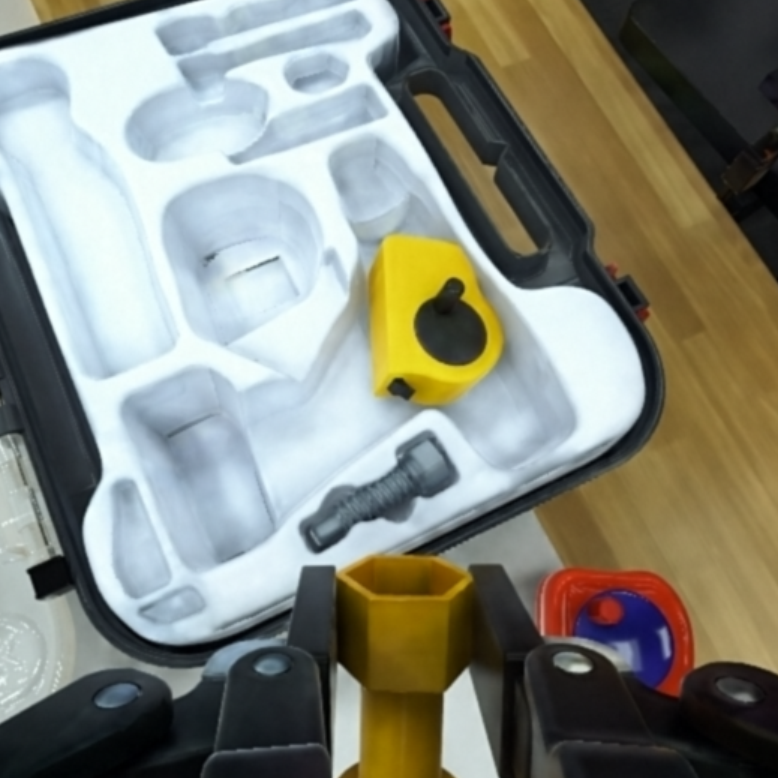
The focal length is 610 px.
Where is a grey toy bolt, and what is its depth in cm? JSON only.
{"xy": [427, 468], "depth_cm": 20.9}
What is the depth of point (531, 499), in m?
0.22
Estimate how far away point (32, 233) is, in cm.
23.6
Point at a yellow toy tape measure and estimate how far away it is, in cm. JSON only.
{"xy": [429, 321], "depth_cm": 23.6}
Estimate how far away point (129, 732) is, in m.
0.07
